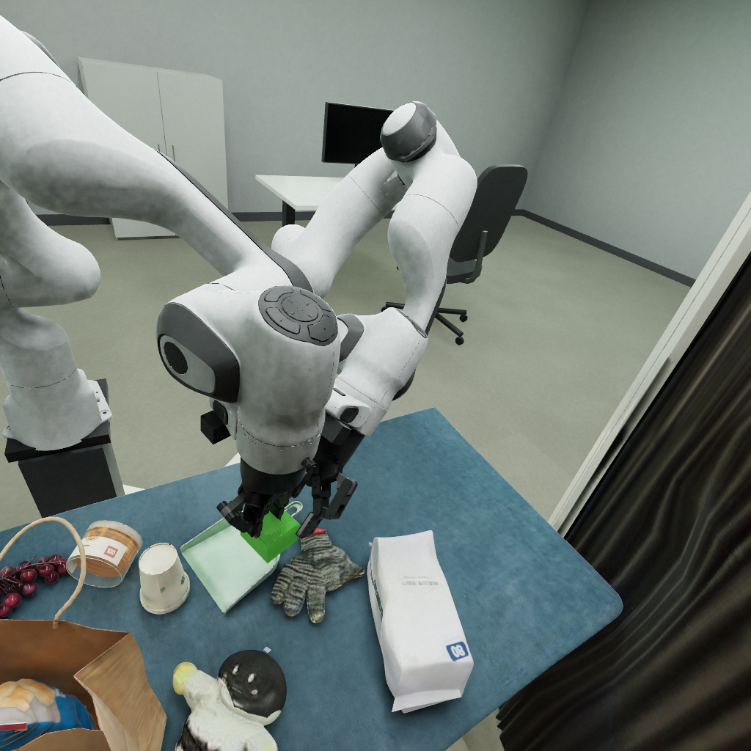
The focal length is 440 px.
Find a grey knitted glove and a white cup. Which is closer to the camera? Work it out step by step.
Grey knitted glove: pixel (324, 568), depth ≈ 73.6 cm
White cup: pixel (155, 589), depth ≈ 63.2 cm
Depths: 63.2 < 73.6
Closer: white cup
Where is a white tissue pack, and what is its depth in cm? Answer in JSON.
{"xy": [410, 592], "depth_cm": 63.0}
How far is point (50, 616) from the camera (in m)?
0.635
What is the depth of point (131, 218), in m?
0.469
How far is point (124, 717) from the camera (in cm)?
44.6
